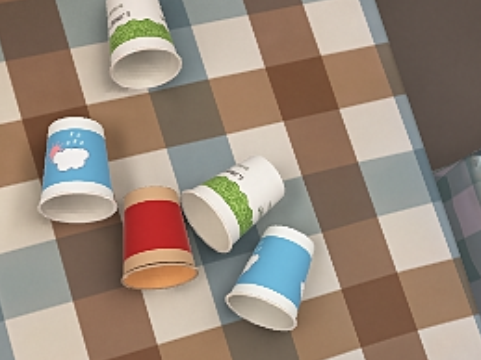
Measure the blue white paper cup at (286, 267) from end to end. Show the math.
Actual size ≈ 10.1 cm
Endpoints: (254, 322), (306, 235)
Apparent size = √((306 − 254)² + (322 − 235)²) = 101 px
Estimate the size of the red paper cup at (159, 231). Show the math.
Actual size ≈ 10.2 cm
Endpoints: (159, 185), (159, 289)
Apparent size = 289 − 185 = 104 px
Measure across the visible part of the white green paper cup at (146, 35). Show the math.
Actual size ≈ 5.9 cm
Endpoints: (109, 37), (170, 34)
Apparent size = √((170 − 109)² + (37 − 34)²) = 61 px
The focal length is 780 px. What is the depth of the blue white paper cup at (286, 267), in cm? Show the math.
Depth = focal length × actual size / apparent size = 780 × 10.1 / 101 = 78.0 cm
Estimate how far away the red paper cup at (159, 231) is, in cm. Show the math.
Depth = focal length × actual size / apparent size = 780 × 10.2 / 104 = 76.5 cm
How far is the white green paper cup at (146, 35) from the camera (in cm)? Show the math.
Depth = focal length × actual size / apparent size = 780 × 5.9 / 61 = 75.4 cm
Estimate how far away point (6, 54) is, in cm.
78.0
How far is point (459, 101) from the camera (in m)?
1.385
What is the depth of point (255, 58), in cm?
83.4
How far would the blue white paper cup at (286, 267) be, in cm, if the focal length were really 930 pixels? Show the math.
Depth = focal length × actual size / apparent size = 930 × 10.1 / 101 = 93.0 cm
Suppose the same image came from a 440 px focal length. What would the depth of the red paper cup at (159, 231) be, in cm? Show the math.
Depth = focal length × actual size / apparent size = 440 × 10.2 / 104 = 43.2 cm
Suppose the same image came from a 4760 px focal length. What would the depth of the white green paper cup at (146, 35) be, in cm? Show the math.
Depth = focal length × actual size / apparent size = 4760 × 5.9 / 61 = 460.4 cm
